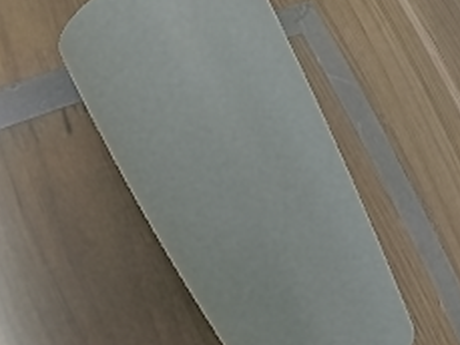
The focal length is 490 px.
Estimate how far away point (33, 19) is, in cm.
22.2
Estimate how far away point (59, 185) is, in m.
0.20
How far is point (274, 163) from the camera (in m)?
0.16
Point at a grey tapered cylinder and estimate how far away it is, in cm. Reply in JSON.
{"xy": [272, 219], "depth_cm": 15.5}
